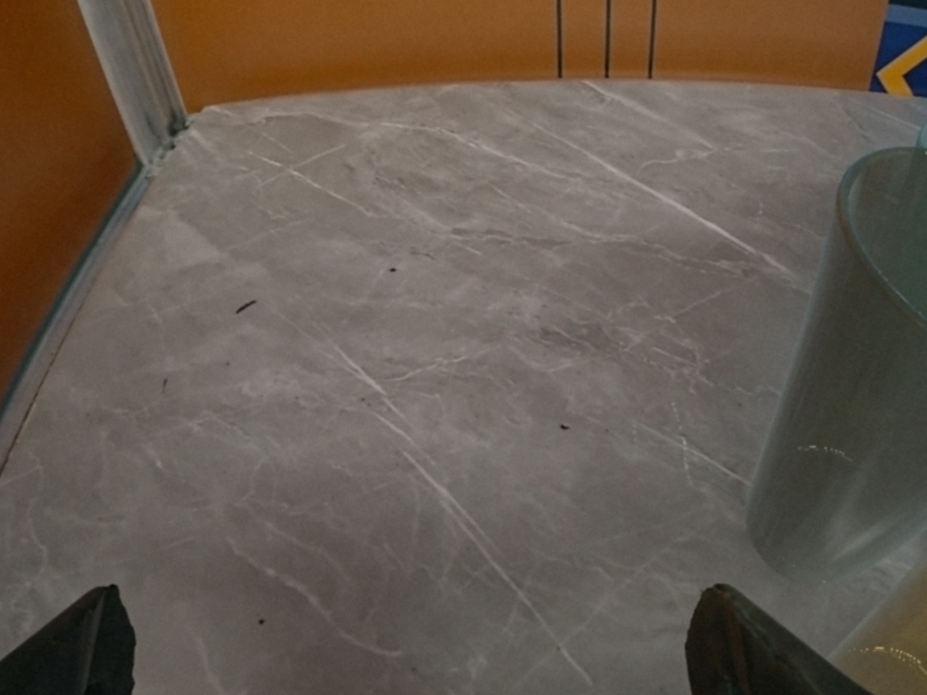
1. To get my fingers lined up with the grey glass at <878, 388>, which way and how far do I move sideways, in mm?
Right 106 mm.
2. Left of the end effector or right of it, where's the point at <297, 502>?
Left.
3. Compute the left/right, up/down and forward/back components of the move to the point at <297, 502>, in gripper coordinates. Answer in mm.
Left 44 mm / down 97 mm / forward 135 mm.
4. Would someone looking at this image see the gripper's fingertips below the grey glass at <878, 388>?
Yes.
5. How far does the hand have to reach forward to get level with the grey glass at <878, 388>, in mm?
41 mm.
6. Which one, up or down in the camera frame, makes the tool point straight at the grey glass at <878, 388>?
Up.
